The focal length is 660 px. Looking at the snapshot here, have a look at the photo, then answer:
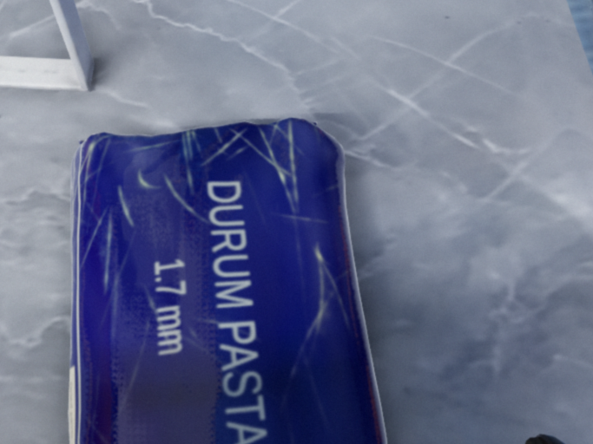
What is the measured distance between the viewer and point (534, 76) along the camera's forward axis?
0.749 ft

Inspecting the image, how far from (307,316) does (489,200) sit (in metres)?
0.086

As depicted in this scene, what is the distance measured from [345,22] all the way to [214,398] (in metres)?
0.146

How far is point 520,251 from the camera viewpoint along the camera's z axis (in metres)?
0.202

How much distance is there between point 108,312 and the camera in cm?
14.6

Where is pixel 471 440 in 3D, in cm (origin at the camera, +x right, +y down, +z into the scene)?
(4.6, 5.8, 17.9)

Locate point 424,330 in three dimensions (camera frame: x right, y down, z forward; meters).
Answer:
(0.036, 0.031, 0.190)

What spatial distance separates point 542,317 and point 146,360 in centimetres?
11.6

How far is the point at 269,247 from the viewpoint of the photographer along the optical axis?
0.512ft

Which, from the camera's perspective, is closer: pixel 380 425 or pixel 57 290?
pixel 380 425

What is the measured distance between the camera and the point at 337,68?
0.223 meters

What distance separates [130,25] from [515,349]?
0.160 metres

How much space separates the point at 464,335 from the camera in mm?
191

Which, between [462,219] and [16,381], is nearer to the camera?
[16,381]

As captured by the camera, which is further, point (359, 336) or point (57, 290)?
point (57, 290)

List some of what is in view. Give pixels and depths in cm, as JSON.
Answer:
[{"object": "white shelf", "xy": [7, 73], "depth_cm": 20.7}]

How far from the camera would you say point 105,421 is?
0.137m

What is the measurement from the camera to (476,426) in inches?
7.12
